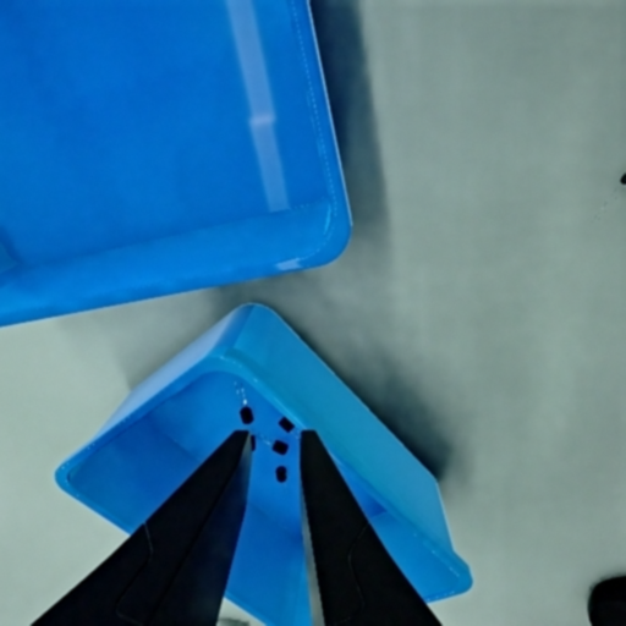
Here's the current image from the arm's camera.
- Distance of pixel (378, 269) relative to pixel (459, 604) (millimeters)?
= 279
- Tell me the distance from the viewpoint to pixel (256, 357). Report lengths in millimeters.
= 145
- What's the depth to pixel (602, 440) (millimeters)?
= 199
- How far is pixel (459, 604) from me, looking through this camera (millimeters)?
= 288
